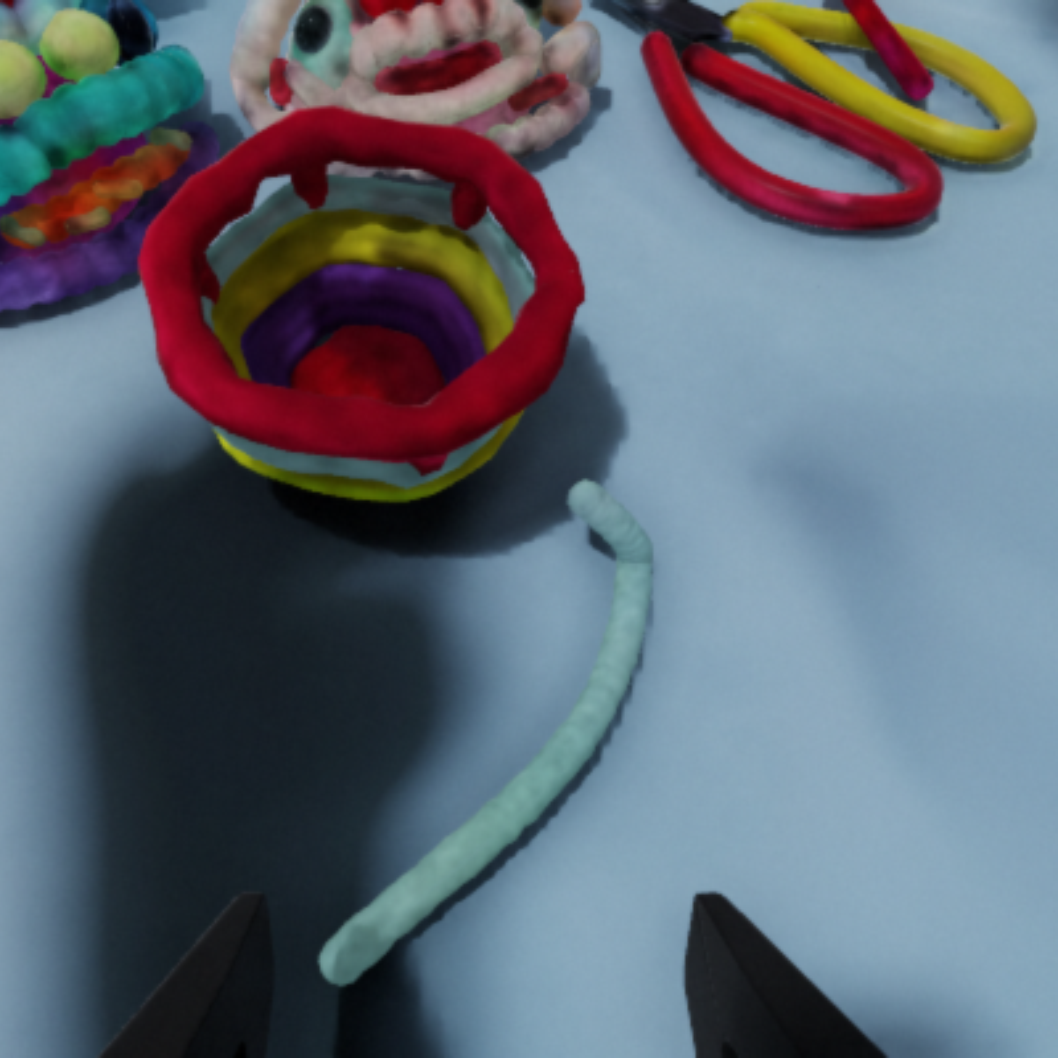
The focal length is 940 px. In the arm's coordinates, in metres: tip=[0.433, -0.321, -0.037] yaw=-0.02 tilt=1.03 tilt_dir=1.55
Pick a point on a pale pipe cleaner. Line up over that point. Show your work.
Pale pipe cleaner: pixel (577, 741)
Where the gripper would land: (475, 978)
Error right in the image ≈ 0.016 m
Error up in the image ≈ 0.033 m
Image right, in the arm's axes = (cos(yaw), sin(yaw)) = (cos(-0.02), sin(-0.02)) = (1.000, -0.020)
Image up, in the arm's axes = (-sin(yaw), cos(yaw)) = (0.020, 1.000)
Move = error right * image right + error up * image up = 0.016 * (1.000, -0.020) + 0.033 * (0.020, 1.000) = (0.017, 0.033) m
New position = tip + move = (0.433, -0.321) + (0.017, 0.033) = (0.450, -0.288) m
Distance to move = sqrt(0.017^2 + 0.033^2) = 0.037 m
Lined up to begin with (within 0.02 m)? 0.037 >= 0.02, so no
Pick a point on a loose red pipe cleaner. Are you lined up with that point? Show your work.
Loose red pipe cleaner: pixel (911, 72)
Where the gripper would land: (475, 978)
Error right in the image ≈ 0.122 m
Error up in the image ≈ 0.222 m
Image right, in the arm's axes = (cos(yaw), sin(yaw)) = (cos(-0.02), sin(-0.02)) = (1.000, -0.020)
Image up, in the arm's axes = (-sin(yaw), cos(yaw)) = (0.020, 1.000)
Move = error right * image right + error up * image up = 0.122 * (1.000, -0.020) + 0.222 * (0.020, 1.000) = (0.126, 0.220) m
New position = tip + move = (0.433, -0.321) + (0.126, 0.220) = (0.559, -0.101) m
Distance to move = sqrt(0.126^2 + 0.220^2) = 0.254 m
Lined up (within 0.02 m)? 0.254 >= 0.02, so no
